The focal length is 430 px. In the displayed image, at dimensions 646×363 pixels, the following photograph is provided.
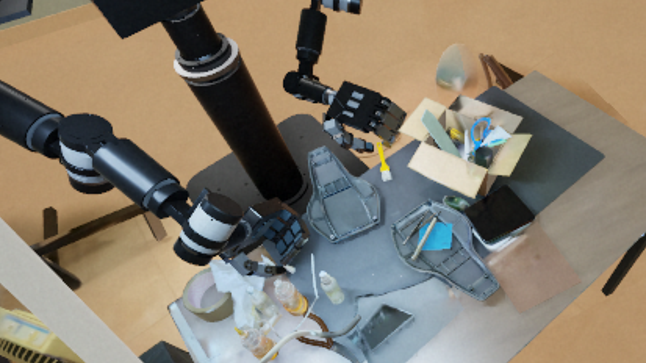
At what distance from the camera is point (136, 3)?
1014 mm

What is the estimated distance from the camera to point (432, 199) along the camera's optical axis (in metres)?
1.062

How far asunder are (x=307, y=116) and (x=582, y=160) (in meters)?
1.132

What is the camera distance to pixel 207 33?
45.56 inches

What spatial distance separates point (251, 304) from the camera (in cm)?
96.9

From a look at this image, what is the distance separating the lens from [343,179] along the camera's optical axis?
3.844 feet

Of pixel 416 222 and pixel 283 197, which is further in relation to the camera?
pixel 283 197

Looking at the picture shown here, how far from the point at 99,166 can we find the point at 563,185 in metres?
0.960

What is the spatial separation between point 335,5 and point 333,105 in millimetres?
314

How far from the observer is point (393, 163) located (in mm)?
1168

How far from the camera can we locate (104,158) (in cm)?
79.0

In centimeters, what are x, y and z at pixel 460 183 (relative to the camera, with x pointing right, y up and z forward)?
(32.8, -0.4, 97.0)

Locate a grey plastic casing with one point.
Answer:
(341, 194)

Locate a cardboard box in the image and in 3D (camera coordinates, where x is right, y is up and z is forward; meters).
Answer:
(429, 160), at (0.263, 0.051, 1.016)

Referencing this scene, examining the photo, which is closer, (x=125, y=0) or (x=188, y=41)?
(x=125, y=0)

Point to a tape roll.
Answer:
(204, 279)

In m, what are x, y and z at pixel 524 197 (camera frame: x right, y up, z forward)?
(0.503, -0.038, 0.988)

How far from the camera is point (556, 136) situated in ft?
3.517

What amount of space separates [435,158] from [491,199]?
0.558ft

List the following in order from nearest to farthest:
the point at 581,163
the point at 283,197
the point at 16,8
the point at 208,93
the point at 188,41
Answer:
1. the point at 16,8
2. the point at 581,163
3. the point at 188,41
4. the point at 208,93
5. the point at 283,197

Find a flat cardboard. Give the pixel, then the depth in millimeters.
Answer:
[535,257], 886 millimeters
